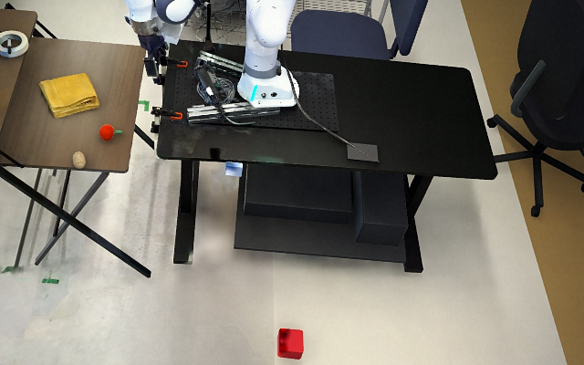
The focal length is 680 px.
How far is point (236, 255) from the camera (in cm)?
298.2
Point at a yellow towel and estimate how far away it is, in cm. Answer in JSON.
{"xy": [74, 88], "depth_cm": 247.8}
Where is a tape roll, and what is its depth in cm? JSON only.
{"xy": [13, 54], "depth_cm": 237.1}
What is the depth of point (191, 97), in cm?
244.9
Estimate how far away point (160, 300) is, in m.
2.801
